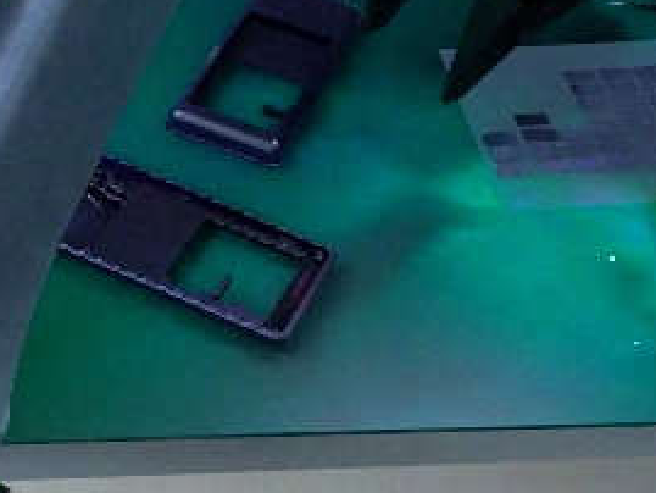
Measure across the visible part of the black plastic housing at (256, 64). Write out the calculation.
Physical size ~ 5.4 cm
Opposite edges: (219, 43), (316, 100)
Size in pixels = sqrt((316 - 219)**2 + (100 - 43)**2) = 113 px
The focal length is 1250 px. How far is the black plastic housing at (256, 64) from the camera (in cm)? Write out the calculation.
Depth = focal length * physical size / size in pixels = 1250 * 5.4 / 113 = 59.7 cm
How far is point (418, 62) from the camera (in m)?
0.641
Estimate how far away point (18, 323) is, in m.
0.281
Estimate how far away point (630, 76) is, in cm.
66.4
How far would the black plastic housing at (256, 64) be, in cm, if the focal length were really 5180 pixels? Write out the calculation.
Depth = focal length * physical size / size in pixels = 5180 * 5.4 / 113 = 247.5 cm
